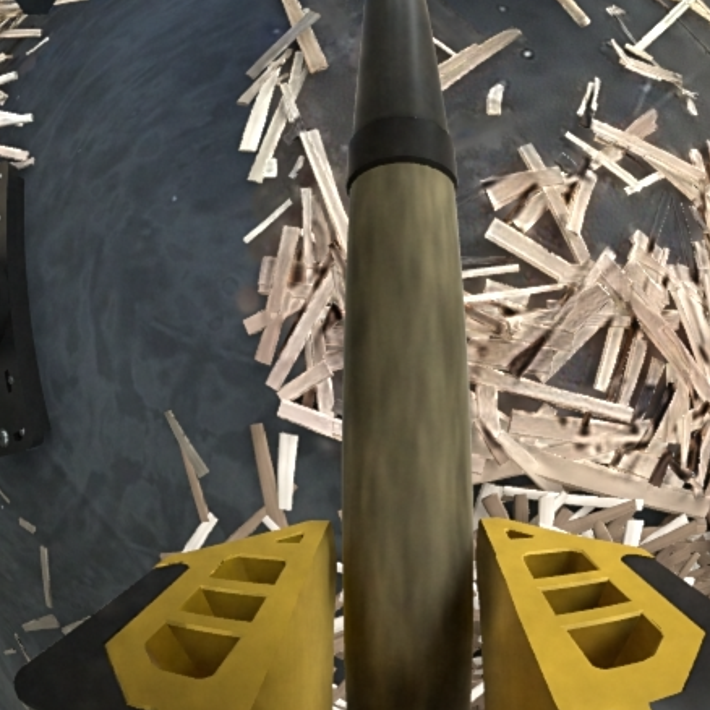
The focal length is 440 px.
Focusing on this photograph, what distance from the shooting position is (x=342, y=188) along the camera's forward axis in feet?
0.694

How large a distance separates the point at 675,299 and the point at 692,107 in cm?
12.5

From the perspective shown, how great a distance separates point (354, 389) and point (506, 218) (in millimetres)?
154

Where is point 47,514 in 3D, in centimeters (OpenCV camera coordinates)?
(-22.2, 11.4, 25.0)

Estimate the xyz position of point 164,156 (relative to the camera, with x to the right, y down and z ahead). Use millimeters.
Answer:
(-115, -114, 226)

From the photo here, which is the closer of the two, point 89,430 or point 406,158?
point 406,158

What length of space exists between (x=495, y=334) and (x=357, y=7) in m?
0.210

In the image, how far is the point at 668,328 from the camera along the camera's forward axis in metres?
0.173

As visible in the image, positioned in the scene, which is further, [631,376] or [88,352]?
[88,352]

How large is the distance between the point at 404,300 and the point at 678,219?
0.200 m

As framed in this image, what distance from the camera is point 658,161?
182 millimetres

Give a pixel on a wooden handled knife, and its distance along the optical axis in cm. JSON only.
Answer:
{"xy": [414, 331], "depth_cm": 8.2}

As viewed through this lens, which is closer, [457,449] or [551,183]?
[457,449]

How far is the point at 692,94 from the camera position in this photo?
0.176 metres

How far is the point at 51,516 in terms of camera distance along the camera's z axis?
9.82 inches

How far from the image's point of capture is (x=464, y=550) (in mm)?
77

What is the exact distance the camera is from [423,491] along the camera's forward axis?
0.075 metres

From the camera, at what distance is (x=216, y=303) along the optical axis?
22.3cm
